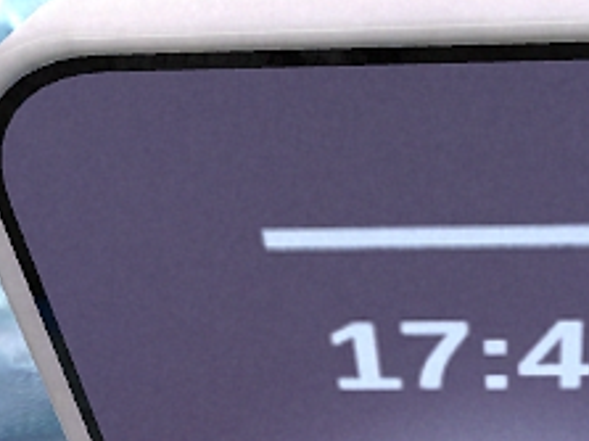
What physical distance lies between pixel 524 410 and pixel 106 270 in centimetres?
3.7

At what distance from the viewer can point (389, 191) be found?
0.07 m

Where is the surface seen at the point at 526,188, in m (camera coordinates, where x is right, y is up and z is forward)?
(0.017, 0.002, 0.070)

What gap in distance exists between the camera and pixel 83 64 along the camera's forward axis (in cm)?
7.1

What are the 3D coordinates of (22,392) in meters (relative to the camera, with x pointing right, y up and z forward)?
(-0.054, -0.035, 0.205)

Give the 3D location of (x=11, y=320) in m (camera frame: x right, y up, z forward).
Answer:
(-0.054, -0.020, 0.197)

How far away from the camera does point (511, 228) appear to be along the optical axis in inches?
2.83

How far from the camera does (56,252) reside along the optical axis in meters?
0.08

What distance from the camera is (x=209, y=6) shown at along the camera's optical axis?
2.74 inches

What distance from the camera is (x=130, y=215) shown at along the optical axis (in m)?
0.08

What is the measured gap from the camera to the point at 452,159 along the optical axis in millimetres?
70

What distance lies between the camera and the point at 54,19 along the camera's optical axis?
0.07 meters

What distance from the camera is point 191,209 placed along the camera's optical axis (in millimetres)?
76

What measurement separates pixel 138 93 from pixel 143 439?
0.04 meters
